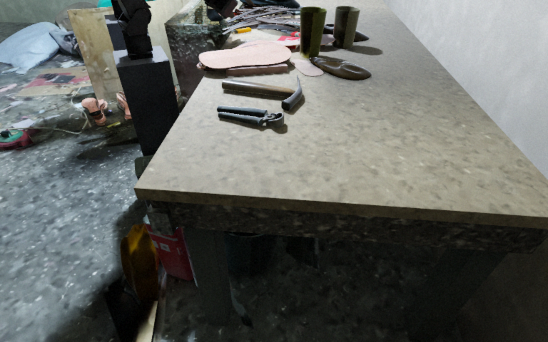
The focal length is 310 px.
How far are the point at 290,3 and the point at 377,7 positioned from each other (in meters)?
0.462

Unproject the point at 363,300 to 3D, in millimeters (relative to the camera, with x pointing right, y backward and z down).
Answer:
(258, -893, 373)

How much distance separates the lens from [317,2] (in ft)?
4.988

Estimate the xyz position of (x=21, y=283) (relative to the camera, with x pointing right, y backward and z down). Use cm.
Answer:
(-76.7, -94.0, 34.3)

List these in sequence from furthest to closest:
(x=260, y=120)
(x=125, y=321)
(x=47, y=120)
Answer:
1. (x=47, y=120)
2. (x=125, y=321)
3. (x=260, y=120)

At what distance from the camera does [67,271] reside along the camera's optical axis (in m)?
0.970

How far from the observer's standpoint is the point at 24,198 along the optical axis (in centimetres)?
121.2

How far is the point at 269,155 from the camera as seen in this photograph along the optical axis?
1.778 ft

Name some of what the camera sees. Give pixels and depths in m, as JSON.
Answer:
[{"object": "green cup", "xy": [311, 37], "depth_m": 0.870}, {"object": "flattened cardboard", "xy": [82, 78], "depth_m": 2.008}]

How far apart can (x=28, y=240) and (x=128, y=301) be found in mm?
471

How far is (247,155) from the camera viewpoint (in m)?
0.540

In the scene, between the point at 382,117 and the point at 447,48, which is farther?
the point at 447,48

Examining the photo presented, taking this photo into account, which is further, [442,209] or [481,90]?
[481,90]

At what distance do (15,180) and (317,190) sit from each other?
4.599ft

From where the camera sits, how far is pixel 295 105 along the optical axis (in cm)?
68.7

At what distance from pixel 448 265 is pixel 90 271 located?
99.9cm

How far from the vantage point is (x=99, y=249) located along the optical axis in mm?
1031

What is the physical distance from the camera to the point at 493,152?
56.6 cm
